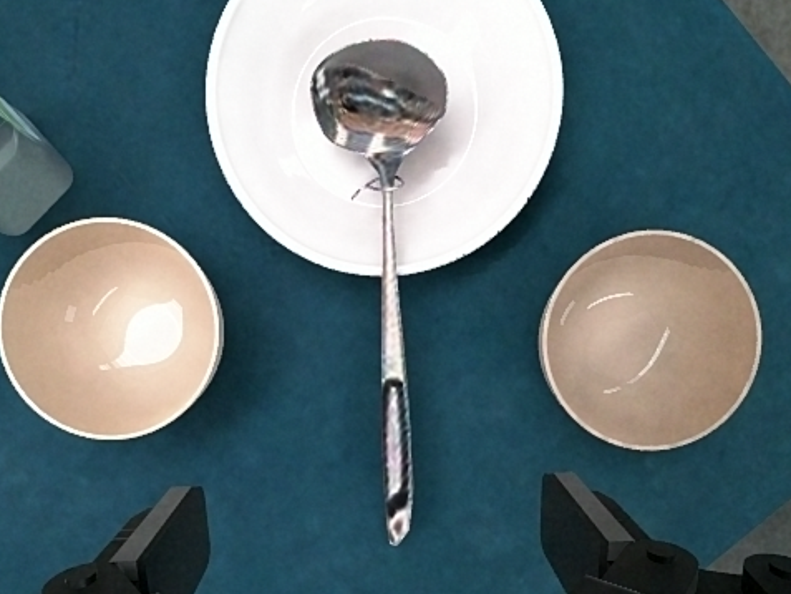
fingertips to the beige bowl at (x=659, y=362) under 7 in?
No.

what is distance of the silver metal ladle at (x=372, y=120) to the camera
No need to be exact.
14 in.

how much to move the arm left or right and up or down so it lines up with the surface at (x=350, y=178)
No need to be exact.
Left: 1 in / up: 4 in.

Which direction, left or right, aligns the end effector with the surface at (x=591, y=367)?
Right.

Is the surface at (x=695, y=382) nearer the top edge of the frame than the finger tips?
Yes.

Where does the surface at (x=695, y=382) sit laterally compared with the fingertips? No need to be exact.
Right: 8 in.

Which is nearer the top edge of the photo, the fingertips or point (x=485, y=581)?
The fingertips.

